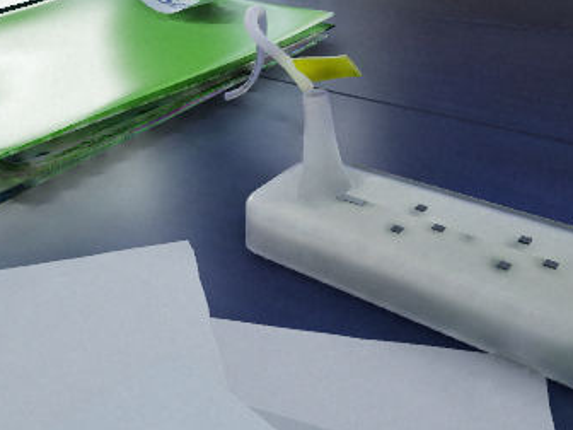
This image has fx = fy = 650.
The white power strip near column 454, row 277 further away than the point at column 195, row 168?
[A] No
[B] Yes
[A] No
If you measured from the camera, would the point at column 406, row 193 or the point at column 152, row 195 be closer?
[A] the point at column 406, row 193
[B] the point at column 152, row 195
[A] the point at column 406, row 193
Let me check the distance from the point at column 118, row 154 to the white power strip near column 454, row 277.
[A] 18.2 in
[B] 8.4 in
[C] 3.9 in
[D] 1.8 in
[B] 8.4 in
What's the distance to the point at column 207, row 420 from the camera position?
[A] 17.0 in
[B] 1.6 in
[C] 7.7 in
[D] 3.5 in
[C] 7.7 in
